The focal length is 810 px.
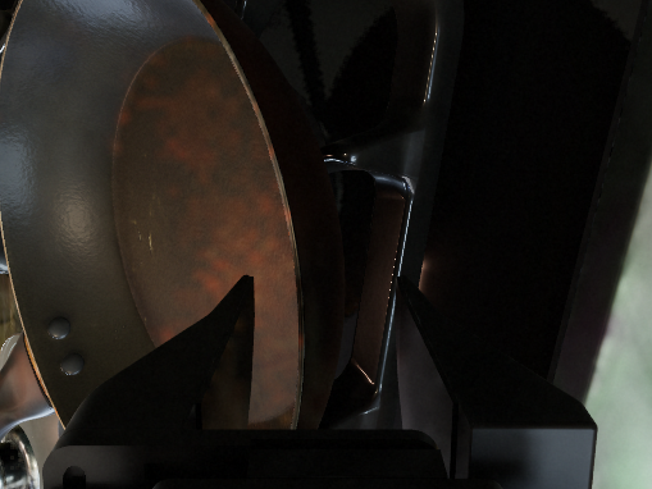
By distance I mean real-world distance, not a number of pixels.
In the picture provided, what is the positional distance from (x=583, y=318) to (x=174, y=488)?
0.554ft

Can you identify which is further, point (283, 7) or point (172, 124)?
point (283, 7)

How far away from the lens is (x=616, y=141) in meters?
0.23

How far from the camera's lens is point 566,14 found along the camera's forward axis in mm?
238

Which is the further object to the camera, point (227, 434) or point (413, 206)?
point (413, 206)

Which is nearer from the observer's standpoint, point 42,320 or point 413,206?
point 413,206

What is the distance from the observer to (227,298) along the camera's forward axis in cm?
18.4

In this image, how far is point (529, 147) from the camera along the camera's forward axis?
0.837ft

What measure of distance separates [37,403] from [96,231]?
3.23 inches

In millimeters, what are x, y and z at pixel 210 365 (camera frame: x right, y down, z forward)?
(-21, 22, 150)

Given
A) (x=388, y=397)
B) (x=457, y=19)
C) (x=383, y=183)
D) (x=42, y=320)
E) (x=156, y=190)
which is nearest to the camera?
(x=457, y=19)

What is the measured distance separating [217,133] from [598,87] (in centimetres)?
12.5

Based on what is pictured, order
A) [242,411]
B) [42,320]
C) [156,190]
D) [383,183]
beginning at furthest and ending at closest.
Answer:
[42,320]
[156,190]
[383,183]
[242,411]

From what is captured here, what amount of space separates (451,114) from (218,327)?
0.14 m

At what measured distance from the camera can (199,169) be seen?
0.29m

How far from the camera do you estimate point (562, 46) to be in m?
0.24

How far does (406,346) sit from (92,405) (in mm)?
75

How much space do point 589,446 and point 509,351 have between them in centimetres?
14.8

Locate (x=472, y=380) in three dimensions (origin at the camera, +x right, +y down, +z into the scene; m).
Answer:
(0.026, 0.024, 0.144)

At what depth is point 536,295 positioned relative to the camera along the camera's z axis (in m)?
0.26

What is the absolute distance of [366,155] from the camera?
0.24 meters

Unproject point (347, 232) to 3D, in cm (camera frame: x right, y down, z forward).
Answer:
(0.9, -0.5, 32.6)

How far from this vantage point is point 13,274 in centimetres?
34.6
